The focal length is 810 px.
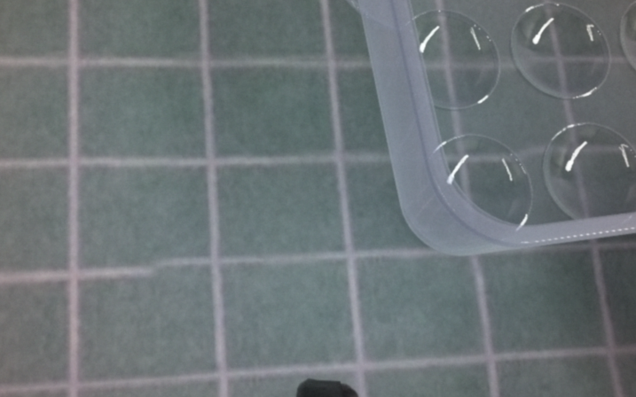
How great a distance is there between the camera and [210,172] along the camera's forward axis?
0.292 meters

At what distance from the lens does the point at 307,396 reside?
104mm

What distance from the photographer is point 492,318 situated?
0.970 feet

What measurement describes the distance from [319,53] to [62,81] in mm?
96

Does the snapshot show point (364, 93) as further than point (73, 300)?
Yes

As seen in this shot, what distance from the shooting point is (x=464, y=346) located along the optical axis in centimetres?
29.1

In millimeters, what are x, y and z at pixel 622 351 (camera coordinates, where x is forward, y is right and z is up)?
(301, 112, -56)

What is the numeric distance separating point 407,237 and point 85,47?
0.449 feet

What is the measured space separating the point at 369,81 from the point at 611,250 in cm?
11.3

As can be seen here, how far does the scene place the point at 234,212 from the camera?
0.289 m

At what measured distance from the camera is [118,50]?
0.981ft

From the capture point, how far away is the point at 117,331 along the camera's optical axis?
0.270 metres

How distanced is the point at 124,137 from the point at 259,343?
87 mm

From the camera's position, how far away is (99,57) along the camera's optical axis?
297mm

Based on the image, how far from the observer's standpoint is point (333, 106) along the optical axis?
1.012ft

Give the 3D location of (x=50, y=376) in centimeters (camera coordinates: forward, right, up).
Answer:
(26.2, -8.6, -5.7)

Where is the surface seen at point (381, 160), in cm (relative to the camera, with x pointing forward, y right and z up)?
(30.6, 2.4, 1.4)

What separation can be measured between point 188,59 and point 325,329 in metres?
0.112

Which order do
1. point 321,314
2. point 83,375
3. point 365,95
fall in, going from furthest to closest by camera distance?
point 365,95
point 321,314
point 83,375

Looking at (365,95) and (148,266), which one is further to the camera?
(365,95)

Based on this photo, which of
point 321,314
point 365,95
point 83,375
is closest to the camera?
point 83,375

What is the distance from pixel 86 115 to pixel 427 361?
0.149m

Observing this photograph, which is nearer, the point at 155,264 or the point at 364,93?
the point at 155,264
